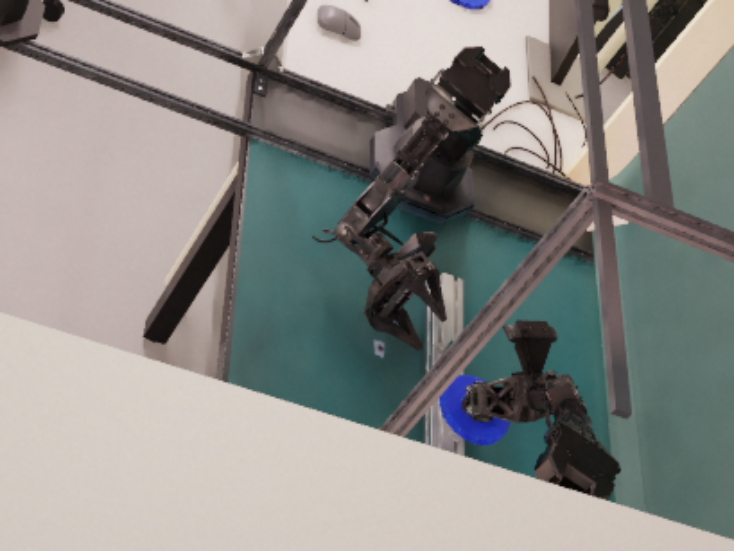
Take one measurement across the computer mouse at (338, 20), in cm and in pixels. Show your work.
Physical size ≈ 9.2 cm
Endpoints: (318, 12), (360, 29)
Size in the image = √((360 - 318)² + (29 - 12)²) = 45 px
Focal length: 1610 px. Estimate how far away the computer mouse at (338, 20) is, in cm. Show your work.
Distance = focal length · physical size / size in the image = 1610 · 9.2 / 45 = 329.2 cm
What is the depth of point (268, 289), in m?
2.612
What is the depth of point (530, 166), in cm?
312.5
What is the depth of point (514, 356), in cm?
280.7
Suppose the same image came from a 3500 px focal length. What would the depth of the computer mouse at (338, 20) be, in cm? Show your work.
Distance = focal length · physical size / size in the image = 3500 · 9.2 / 45 = 715.6 cm
